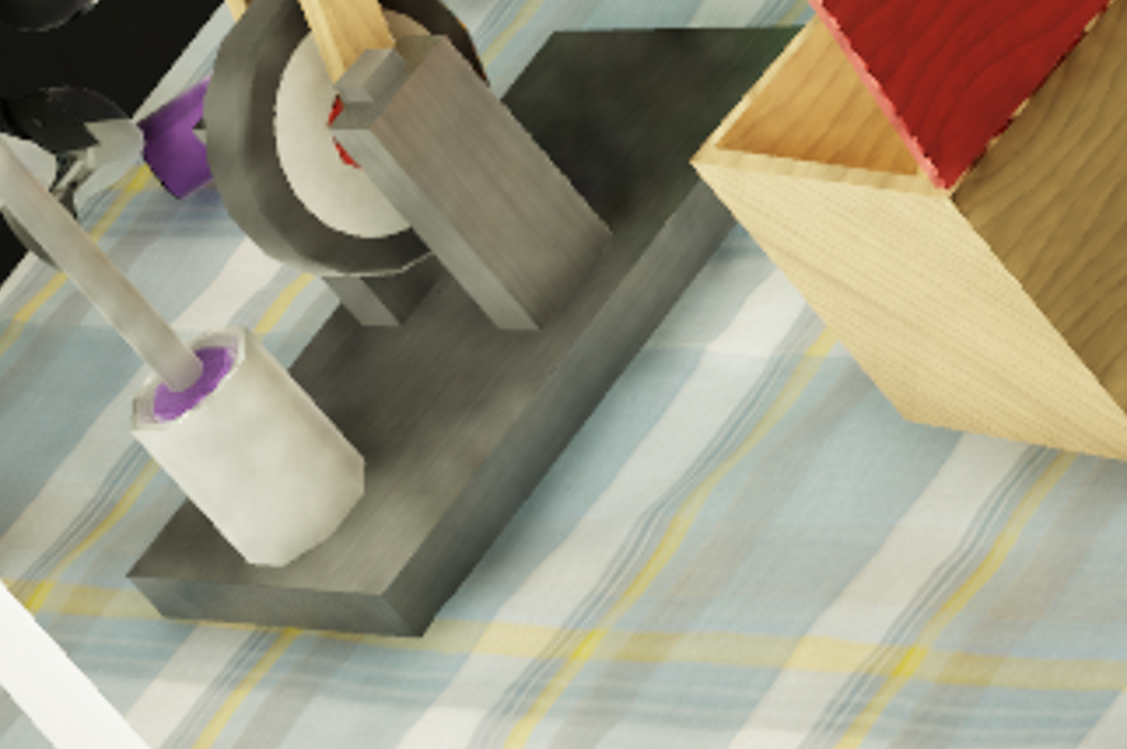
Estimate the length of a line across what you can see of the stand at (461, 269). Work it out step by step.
Physical span: about 14.5 cm
Edge pixels: (195, 619), (645, 28)
Span in the image = sqrt((645 - 195)^2 + (619 - 28)^2) = 743 px
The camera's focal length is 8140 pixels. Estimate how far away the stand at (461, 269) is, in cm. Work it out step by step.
Distance from the camera = focal length * physical span / span in the image = 8140 * 14.5 / 743 = 158.9 cm
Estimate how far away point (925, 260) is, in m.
1.34
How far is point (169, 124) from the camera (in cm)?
163.6
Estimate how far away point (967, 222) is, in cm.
131.7
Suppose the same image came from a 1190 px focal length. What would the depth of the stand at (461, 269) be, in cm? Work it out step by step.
Distance from the camera = focal length * physical span / span in the image = 1190 * 14.5 / 743 = 23.2 cm
